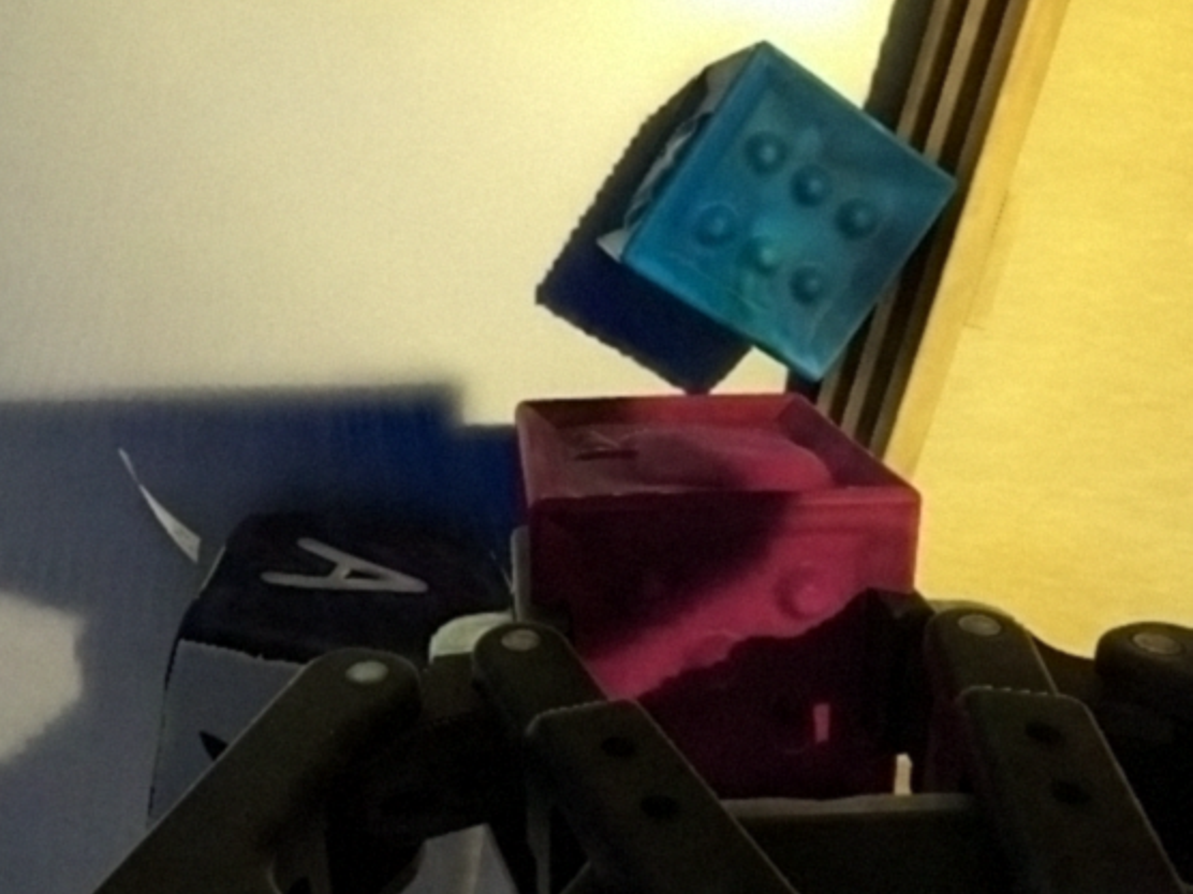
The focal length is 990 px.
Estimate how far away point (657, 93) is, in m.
0.258
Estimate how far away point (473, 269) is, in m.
0.270
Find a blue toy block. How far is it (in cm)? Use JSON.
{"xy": [777, 262], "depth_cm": 22.0}
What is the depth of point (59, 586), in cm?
29.3
